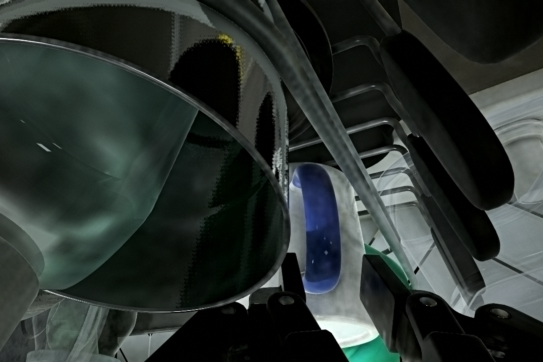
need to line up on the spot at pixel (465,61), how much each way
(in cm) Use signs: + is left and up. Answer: (-14.8, +10.5)
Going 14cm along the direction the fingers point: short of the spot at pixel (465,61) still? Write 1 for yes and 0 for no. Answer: 1
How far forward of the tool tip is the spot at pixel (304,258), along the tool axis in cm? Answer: 3.4
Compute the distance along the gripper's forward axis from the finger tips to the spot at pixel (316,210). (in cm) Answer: 1.1
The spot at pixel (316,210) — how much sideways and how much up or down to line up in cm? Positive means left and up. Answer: (+0.3, +2.5)
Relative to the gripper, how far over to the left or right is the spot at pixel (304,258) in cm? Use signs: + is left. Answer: +0.4
